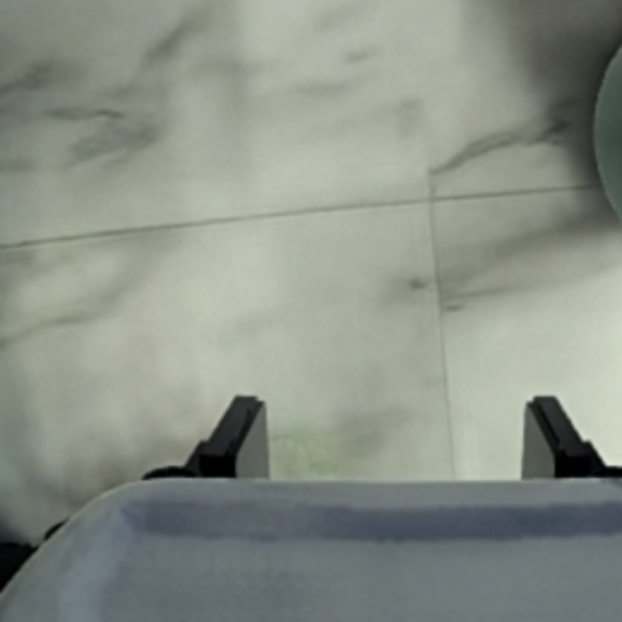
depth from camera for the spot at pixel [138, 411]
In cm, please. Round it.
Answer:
40 centimetres from the camera.
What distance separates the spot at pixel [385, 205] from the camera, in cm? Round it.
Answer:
Looks like 37 centimetres.
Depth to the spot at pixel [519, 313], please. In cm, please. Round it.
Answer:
It's roughly 37 centimetres from the lens.
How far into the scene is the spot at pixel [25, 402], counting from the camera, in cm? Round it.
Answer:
Around 41 centimetres.
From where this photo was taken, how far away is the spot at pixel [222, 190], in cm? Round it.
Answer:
Roughly 37 centimetres from the viewpoint.
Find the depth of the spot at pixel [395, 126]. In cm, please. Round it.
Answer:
The spot at pixel [395, 126] sits about 36 centimetres away.
